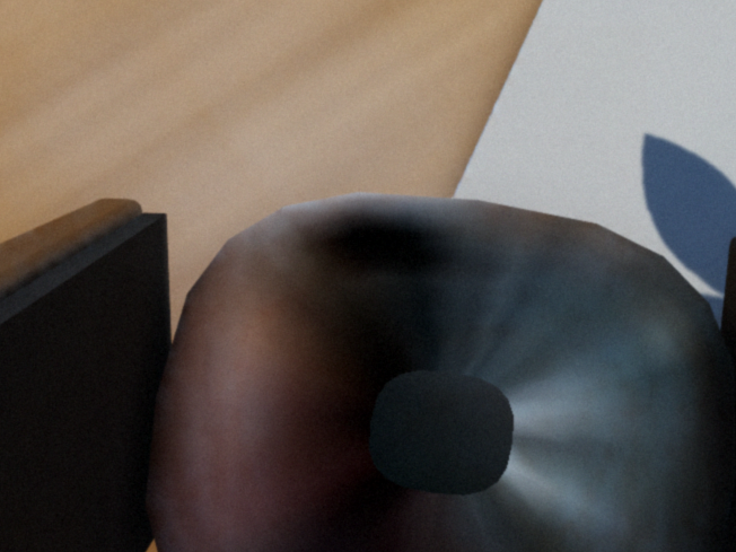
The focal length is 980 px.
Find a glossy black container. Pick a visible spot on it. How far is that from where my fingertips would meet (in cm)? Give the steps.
Where the fingertips would meet: at (449, 370), depth ≈ 9.2 cm
Glossy black container: at (483, 406), depth ≈ 7.7 cm
Ahead = object depth - fingertip depth = 7.7 - 9.2 = -1.5 cm
Right of the fingertips ≈ 0.3 cm
Down from the fingertips ≈ 0.1 cm
Straight-line distance = √(ahead² + right² + down²) = √((-1.5)² + 0.3² + 0.1²) = 1.5 cm
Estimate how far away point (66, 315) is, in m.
0.066
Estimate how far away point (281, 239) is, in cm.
8.2
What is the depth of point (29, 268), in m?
0.066
